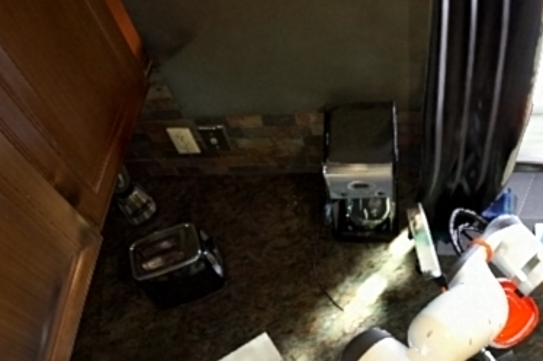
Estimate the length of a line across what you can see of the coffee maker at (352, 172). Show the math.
Physical span ≈ 17.2 cm
Opposite edges: (323, 173), (396, 171)
Apparent span = √((396 - 323)² + (173 - 171)²) = 73 px
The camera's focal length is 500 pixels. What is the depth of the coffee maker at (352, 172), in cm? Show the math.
Depth = focal length · physical span / apparent span = 500 · 17.2 / 73 = 117.8 cm
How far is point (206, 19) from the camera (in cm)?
111.4
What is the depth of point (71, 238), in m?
0.89
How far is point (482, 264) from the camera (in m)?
0.81
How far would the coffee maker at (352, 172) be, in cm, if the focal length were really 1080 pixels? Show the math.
Depth = focal length · physical span / apparent span = 1080 · 17.2 / 73 = 254.5 cm
